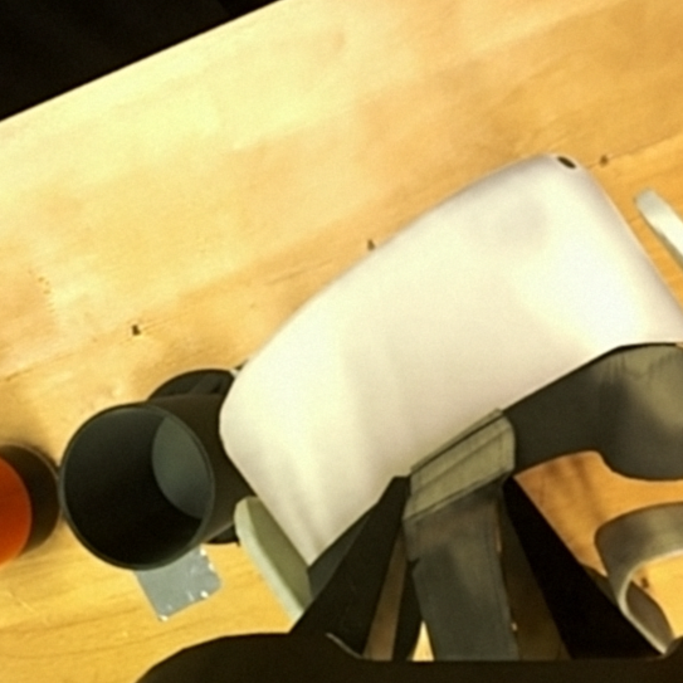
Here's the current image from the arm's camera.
relative depth the spot at column 619, row 121 wrt the spot at column 316, row 512: 9.1cm.
measured depth of the spot at column 180, row 121: 32.1cm.
nearer to lens (the spot at column 292, row 57 / the spot at column 306, row 354): The spot at column 306, row 354.
camera-to-spot at column 404, row 642 distance: 18.4cm.
lens-to-spot at column 491, row 151 distance: 26.6cm.
